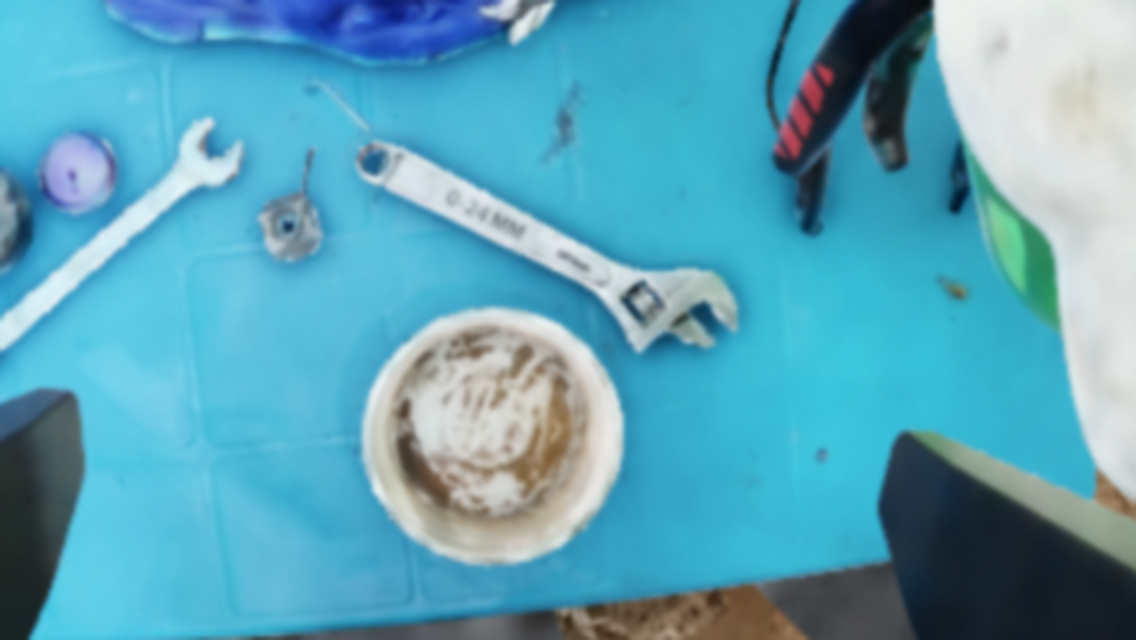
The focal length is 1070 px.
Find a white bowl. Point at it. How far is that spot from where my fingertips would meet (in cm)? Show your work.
Where the fingertips would meet: pixel (494, 463), depth ≈ 11.0 cm
White bowl: pixel (471, 465), depth ≈ 49.9 cm
Ahead = object depth − fingertip depth = 49.9 − 11.0 = 38.9 cm
Right of the fingertips ≈ 0.7 cm
Down from the fingertips ≈ 4.4 cm
Straight-line distance = √(ahead² + right² + down²) = √(38.9² + 0.7² + 4.4²) = 39.2 cm
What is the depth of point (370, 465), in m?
0.45
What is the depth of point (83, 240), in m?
0.49
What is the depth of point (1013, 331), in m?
0.50
